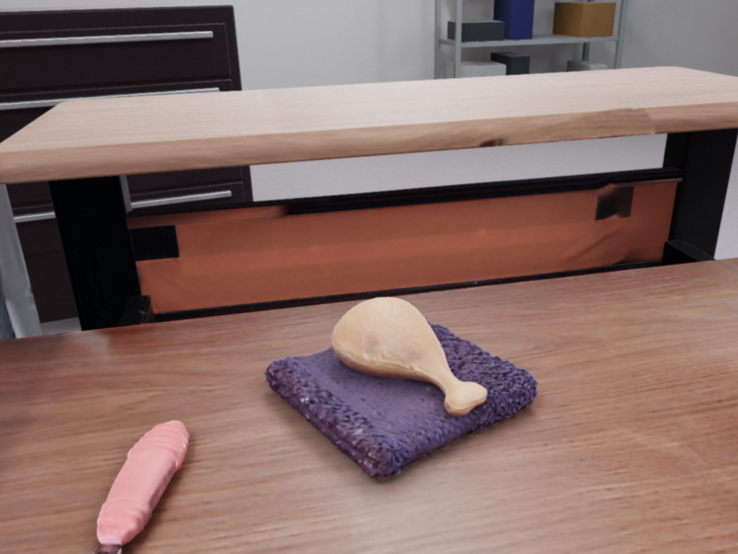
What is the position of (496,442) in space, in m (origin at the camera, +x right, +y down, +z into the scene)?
(0.062, 0.080, 0.321)

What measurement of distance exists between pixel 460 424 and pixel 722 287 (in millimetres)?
271

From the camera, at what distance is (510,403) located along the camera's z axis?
329mm

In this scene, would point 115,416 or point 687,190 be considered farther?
point 687,190

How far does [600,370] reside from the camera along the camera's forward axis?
37.6 cm

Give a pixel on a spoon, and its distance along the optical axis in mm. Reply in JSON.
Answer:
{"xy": [140, 484], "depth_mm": 278}

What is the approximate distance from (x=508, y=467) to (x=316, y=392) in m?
0.10

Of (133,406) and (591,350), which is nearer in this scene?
(133,406)

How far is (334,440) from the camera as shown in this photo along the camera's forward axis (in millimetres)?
310

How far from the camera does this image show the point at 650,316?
43.5 cm

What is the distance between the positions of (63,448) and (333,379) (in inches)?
5.33

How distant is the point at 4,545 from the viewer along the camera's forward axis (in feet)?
0.89

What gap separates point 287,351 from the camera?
0.41 meters

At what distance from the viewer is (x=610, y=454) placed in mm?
310

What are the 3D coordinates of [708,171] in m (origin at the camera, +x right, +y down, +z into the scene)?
(0.304, -0.094, 0.589)

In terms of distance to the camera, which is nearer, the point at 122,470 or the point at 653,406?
the point at 122,470

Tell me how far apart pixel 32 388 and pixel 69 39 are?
4.388ft

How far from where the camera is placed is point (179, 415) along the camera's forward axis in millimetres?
350
